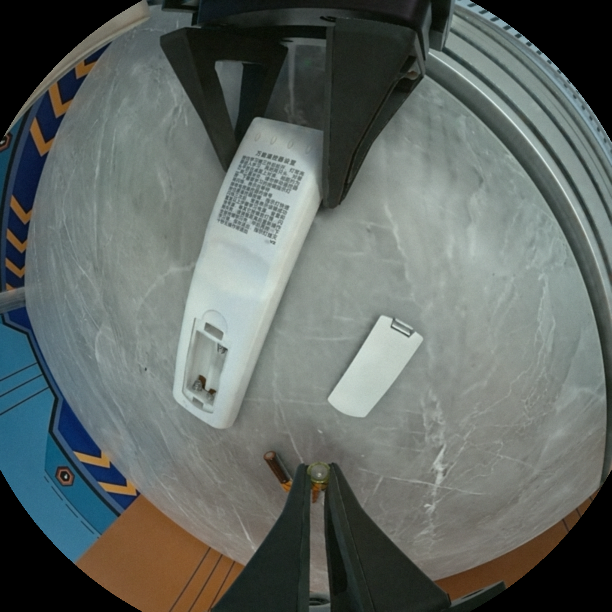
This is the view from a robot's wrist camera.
the white remote control seen at (252, 284) range from camera (inches)	4
line length the surface at (492, 474) to the white remote control seen at (252, 284) (inches)	9
viewer distance to the surface at (492, 474) (inches)	5
more remote of the surface at (435, 118) and the surface at (189, 396)	surface at (189, 396)
deeper of the surface at (336, 367) and the surface at (325, 140)	surface at (336, 367)
direct distance the surface at (458, 348)–the surface at (435, 118) (inches)	5
distance camera to the surface at (458, 348) (inches)	4
